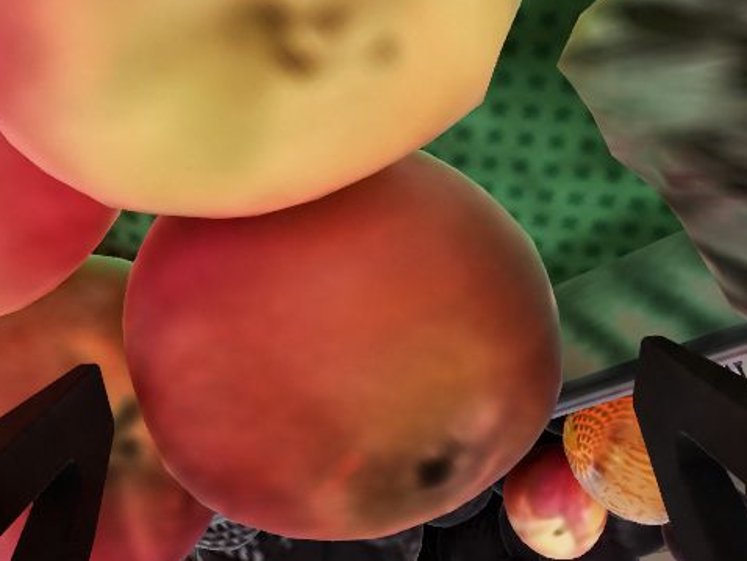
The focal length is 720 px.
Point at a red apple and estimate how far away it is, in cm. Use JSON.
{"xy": [380, 385], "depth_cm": 9.5}
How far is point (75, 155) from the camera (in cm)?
7.8
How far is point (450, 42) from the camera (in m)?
0.08
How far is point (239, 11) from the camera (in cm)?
6.9
